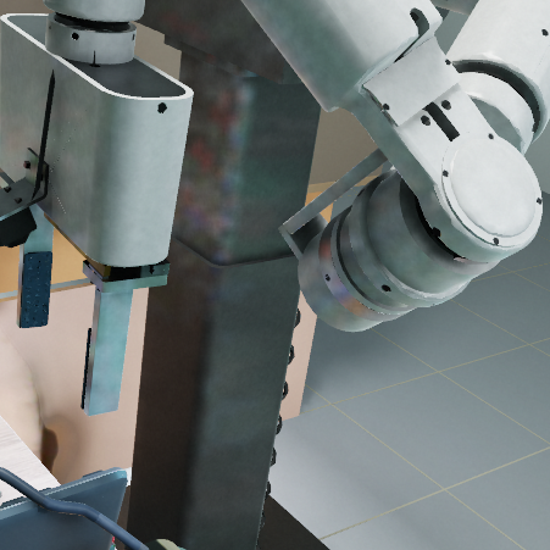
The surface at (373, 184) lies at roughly 53.7 cm from the camera.
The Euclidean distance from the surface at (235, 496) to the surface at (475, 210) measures 86.8 cm.
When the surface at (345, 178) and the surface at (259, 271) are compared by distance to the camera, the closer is the surface at (345, 178).
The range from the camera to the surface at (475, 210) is 47.8 cm.
